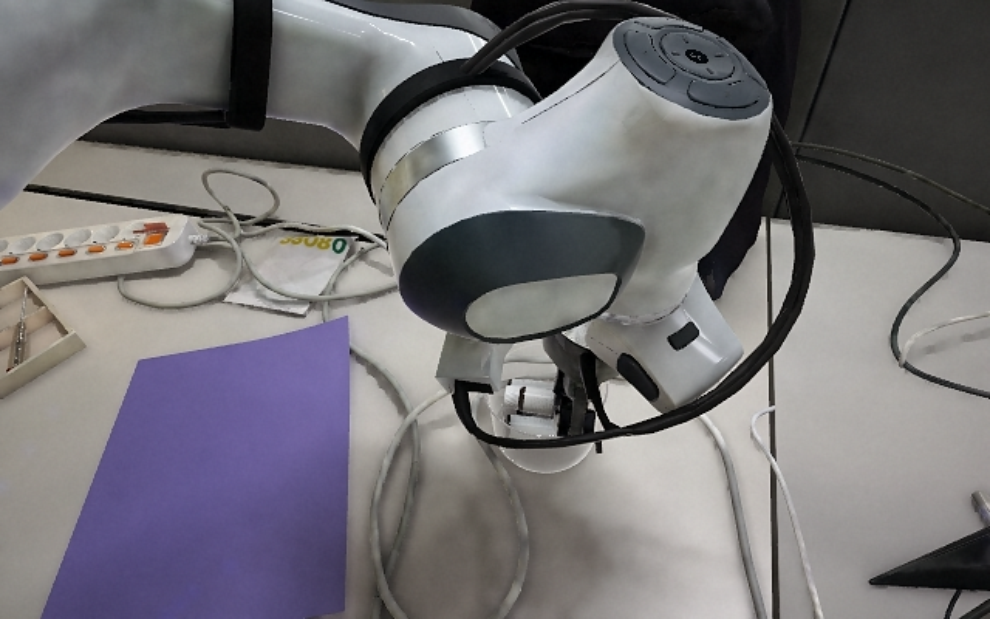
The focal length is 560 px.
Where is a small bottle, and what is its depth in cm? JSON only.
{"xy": [540, 400], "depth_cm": 51.4}
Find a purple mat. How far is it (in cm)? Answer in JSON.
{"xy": [150, 534], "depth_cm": 51.7}
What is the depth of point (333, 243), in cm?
77.8
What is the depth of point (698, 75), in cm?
21.4
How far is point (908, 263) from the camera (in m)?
0.682
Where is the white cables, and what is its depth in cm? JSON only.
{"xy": [392, 448], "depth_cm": 54.2}
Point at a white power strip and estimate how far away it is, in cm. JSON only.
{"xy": [16, 259], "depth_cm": 77.0}
